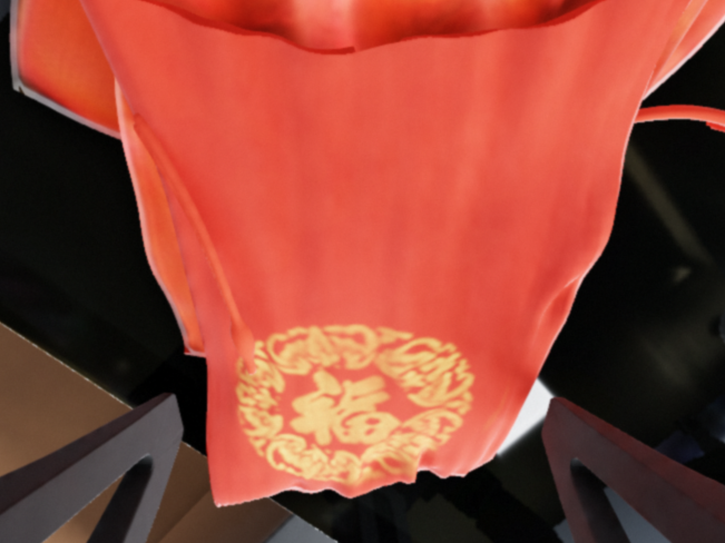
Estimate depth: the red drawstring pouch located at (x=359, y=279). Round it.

0.08 m.

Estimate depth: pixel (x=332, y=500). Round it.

0.14 m.

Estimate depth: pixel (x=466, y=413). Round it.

0.10 m.

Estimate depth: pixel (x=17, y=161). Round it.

0.10 m.

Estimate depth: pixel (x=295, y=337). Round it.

0.09 m.

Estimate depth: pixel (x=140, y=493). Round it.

0.09 m.

